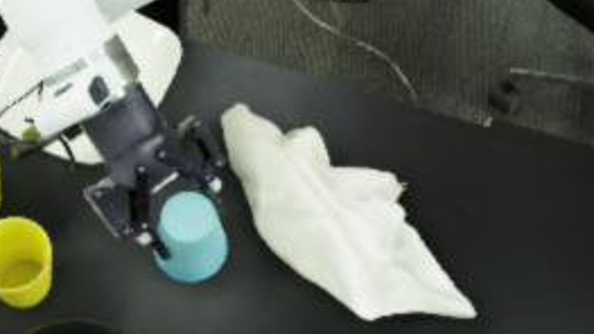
> How far away does the blue cup at (184, 222) sit from the point where this was shot? (Unit: m)
1.008 meters
> depth of the white towel at (364, 224)
(Unit: m)
1.046 meters
> How far is the spot at (389, 235) from where the picture was taken? (Unit: m)
1.052 meters
> Report the depth value at the spot at (461, 86). (Unit: m)
2.068 meters
> what is distance between the white towel at (364, 224) and the blue cup at (184, 222)
(Unit: m)
0.185 meters
